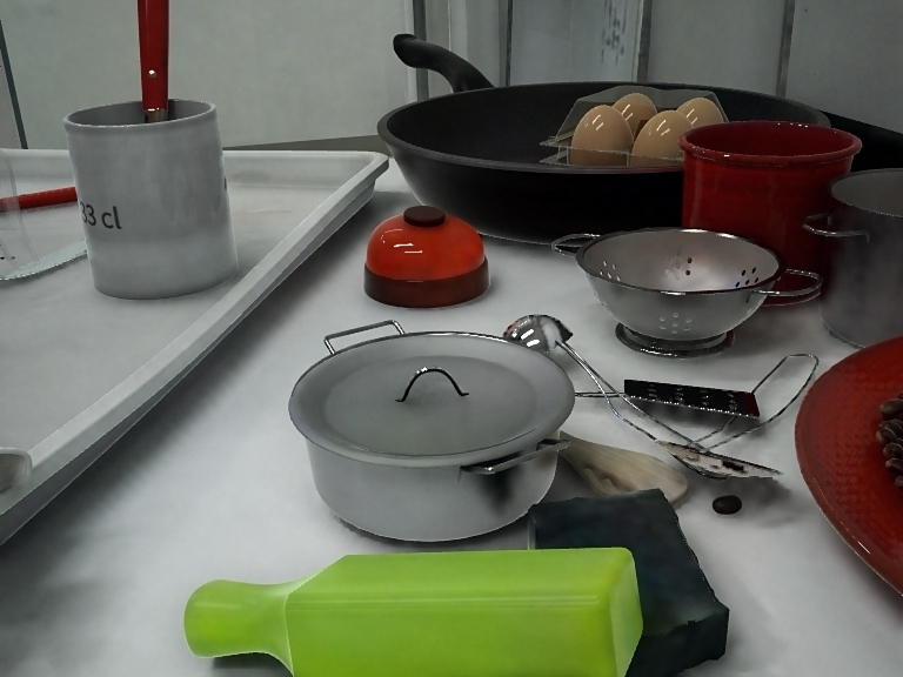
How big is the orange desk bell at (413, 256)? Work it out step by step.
Physical size ~ 6.5 cm
Opposite edges: (366, 256), (485, 256)
Size in the image = 485 - 366 = 119 px
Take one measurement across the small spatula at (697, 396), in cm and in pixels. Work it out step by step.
Physical size ~ 5.4 cm
Opposite edges: (624, 385), (756, 406)
Size in the image = sqrt((756 - 624)**2 + (406 - 385)**2) = 134 px
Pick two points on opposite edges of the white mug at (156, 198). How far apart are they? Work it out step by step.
Physical size ~ 7.9 cm
Opposite edges: (80, 209), (227, 188)
Size in the image = sqrt((227 - 80)**2 + (209 - 188)**2) = 148 px
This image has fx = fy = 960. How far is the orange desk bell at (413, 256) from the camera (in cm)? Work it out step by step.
Distance = focal length * physical size / size in the image = 960 * 6.5 / 119 = 52.4 cm
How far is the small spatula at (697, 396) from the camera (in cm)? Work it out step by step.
Distance = focal length * physical size / size in the image = 960 * 5.4 / 134 = 38.7 cm
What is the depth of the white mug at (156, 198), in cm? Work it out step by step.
Distance = focal length * physical size / size in the image = 960 * 7.9 / 148 = 51.2 cm
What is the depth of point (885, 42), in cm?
85.7
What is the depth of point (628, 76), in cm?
137.7
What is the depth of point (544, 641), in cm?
21.6
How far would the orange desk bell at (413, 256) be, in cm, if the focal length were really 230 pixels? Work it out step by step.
Distance = focal length * physical size / size in the image = 230 * 6.5 / 119 = 12.6 cm
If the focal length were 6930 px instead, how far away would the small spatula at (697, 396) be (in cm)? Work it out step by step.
Distance = focal length * physical size / size in the image = 6930 * 5.4 / 134 = 279.3 cm
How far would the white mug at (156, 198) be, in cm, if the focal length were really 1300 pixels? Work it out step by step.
Distance = focal length * physical size / size in the image = 1300 * 7.9 / 148 = 69.4 cm
